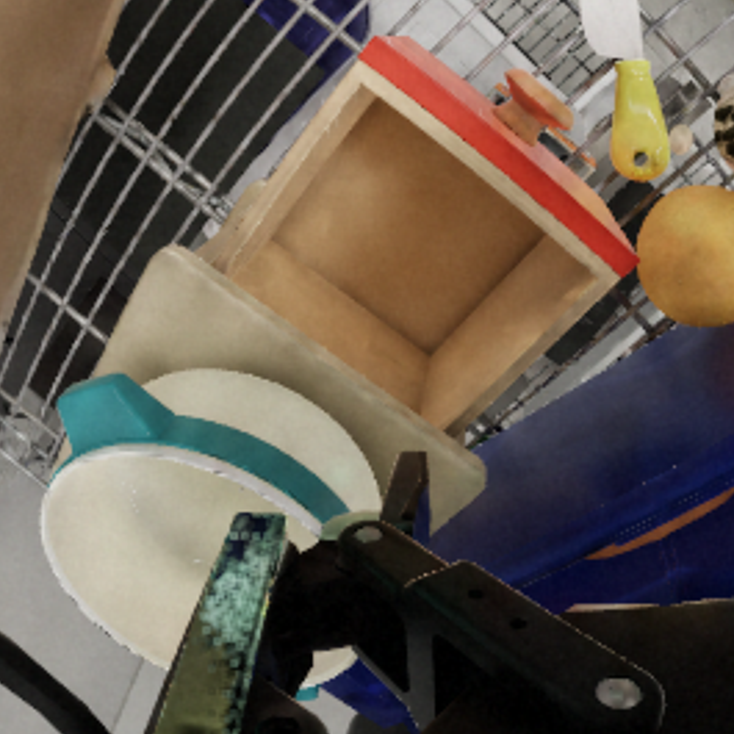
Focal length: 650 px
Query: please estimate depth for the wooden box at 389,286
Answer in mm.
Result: 318mm
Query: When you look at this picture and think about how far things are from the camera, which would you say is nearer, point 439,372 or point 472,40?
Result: point 439,372
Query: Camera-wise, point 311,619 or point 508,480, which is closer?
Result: point 311,619
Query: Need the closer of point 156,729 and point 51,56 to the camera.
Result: point 156,729
